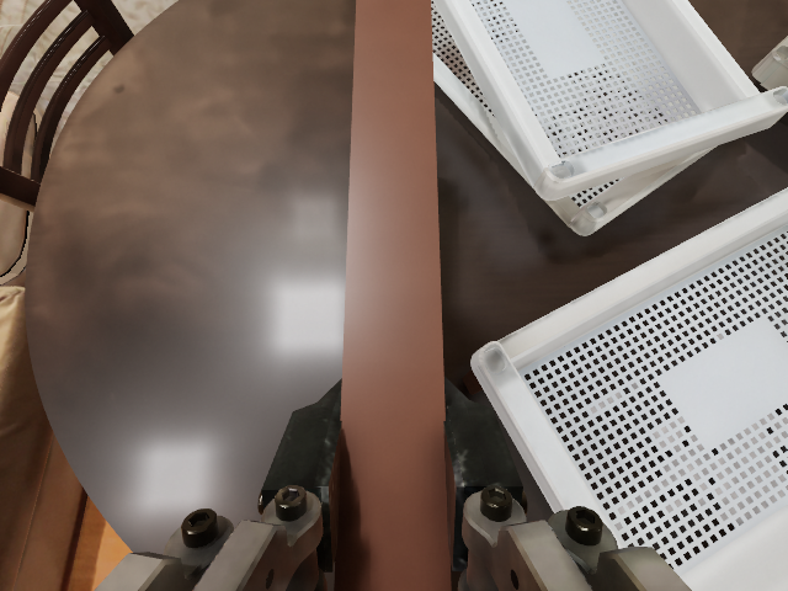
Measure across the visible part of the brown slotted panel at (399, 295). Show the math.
True size ≈ 2.4 cm
Edges: (344, 295), (440, 295)
Apparent size = 440 − 344 = 96 px
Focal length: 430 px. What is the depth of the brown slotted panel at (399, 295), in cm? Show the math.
Depth = focal length × true size ÷ apparent size = 430 × 2.4 ÷ 96 = 10.8 cm
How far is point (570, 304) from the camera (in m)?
0.45
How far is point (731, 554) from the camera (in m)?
0.40
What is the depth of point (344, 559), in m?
0.09
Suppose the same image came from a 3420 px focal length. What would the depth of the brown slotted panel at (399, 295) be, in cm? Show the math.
Depth = focal length × true size ÷ apparent size = 3420 × 2.4 ÷ 96 = 85.5 cm
